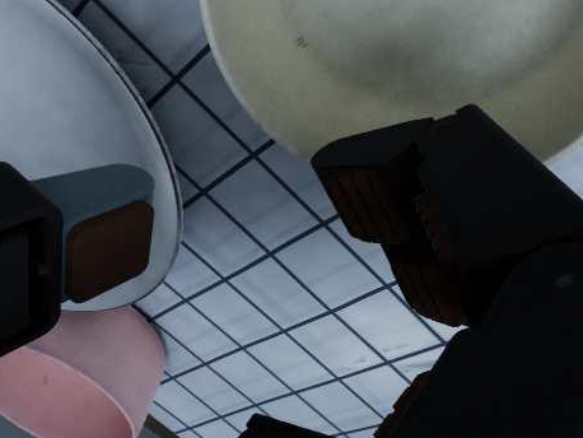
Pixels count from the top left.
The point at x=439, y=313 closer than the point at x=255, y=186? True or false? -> True.
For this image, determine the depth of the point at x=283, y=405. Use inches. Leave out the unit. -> 14.8
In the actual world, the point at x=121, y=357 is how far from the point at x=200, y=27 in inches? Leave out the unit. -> 7.7
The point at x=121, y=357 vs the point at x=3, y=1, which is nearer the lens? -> point at x=3, y=1
